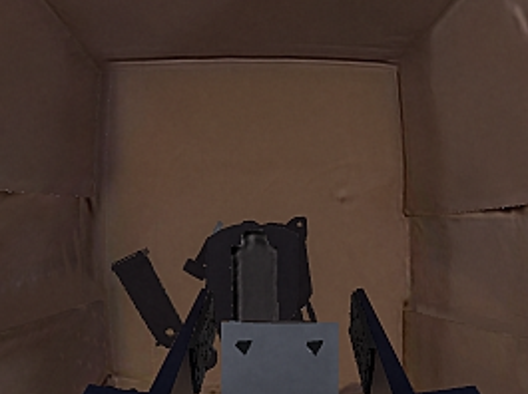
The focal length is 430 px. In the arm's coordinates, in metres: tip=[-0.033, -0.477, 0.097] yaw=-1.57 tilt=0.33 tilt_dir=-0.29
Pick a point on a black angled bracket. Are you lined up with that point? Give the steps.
Black angled bracket: pixel (164, 317)
Going straight down, the gripper lands at: (270, 287)
Error right in the image ≈ -0.085 m
Error up in the image ≈ -0.035 m
Image right, in the arm's axes = (cos(yaw), sin(yaw)) = (cos(-1.57), sin(-1.57)) = (0.001, -1.000)
Image up, in the arm's axes = (-sin(yaw), cos(yaw)) = (1.000, 0.001)
Move = error right * image right + error up * image up = -0.085 * (0.001, -1.000) + (-0.035) * (1.000, 0.001) = (-0.035, 0.085) m
New position = tip + move = (-0.033, -0.477) + (-0.035, 0.085) = (-0.068, -0.392) m
Distance to move = sqrt((-0.035)^2 + 0.085^2) = 0.092 m
Lined up (within 0.02 m)? 0.092 >= 0.02, so no
